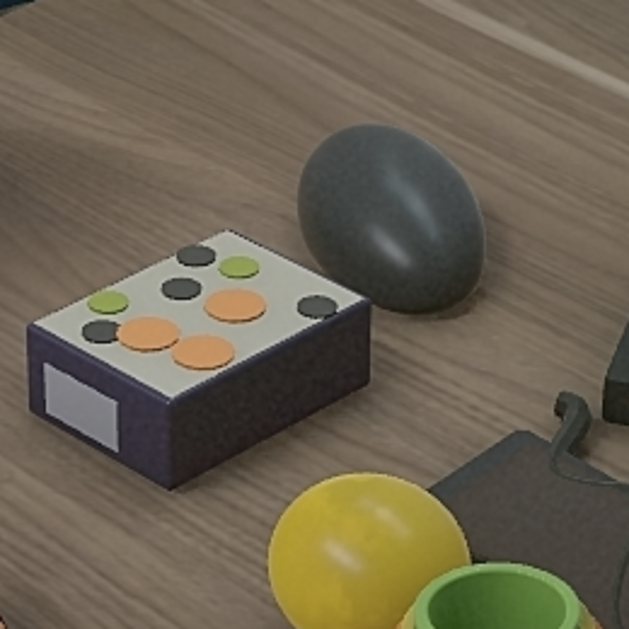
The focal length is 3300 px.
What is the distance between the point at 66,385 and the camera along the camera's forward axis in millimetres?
1160

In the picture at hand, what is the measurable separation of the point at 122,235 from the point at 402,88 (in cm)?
17.4

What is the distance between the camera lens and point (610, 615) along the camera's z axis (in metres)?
1.065

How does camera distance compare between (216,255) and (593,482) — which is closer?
(593,482)

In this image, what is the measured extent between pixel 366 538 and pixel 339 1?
1.641 feet

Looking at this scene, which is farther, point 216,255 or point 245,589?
point 216,255

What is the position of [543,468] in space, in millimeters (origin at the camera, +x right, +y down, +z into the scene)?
(79, 53, 1140)

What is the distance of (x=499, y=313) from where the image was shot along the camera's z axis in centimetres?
125.1

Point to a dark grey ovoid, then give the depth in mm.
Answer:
(419, 247), 1240 mm

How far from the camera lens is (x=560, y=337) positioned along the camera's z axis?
123.6 cm

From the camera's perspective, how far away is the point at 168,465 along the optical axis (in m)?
1.136

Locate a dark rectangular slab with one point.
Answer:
[518,499]

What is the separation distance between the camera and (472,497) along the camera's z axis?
44.23 inches

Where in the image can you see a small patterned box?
[235, 366]

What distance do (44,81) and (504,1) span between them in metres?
0.219

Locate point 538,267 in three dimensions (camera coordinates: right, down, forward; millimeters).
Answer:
(87, -18, 1282)

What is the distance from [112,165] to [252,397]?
22.3cm

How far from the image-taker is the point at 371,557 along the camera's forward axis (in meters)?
1.031

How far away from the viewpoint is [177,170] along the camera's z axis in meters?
1.346
